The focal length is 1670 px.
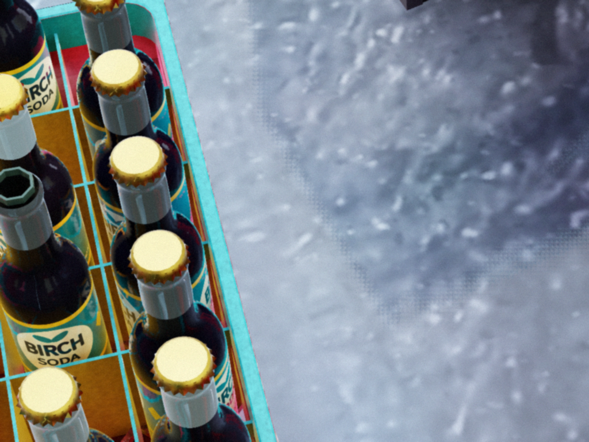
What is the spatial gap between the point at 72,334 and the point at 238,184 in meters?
0.794

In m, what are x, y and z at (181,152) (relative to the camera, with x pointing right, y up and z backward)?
(-0.073, 0.044, -1.073)

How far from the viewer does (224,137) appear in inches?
68.76

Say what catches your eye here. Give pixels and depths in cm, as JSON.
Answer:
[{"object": "dark glass bottle", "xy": [43, 404], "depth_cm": 77.0}]

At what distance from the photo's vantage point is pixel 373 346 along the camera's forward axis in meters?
1.587

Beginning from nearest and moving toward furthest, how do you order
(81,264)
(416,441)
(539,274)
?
(81,264)
(416,441)
(539,274)

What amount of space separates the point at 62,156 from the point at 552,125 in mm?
776

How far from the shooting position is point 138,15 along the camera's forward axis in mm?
1084

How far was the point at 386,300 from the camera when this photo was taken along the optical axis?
161.7 centimetres

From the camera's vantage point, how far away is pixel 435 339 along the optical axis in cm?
158.8

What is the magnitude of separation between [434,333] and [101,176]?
27.73 inches

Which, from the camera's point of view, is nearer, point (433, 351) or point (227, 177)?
point (433, 351)

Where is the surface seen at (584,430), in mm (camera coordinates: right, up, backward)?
(264, -191, -1522)

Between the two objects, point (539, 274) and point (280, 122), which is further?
point (280, 122)

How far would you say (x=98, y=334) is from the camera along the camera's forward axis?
0.950 m

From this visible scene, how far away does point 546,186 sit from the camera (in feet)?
5.533

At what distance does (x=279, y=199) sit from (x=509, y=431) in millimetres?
345

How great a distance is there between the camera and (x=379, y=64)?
5.884ft
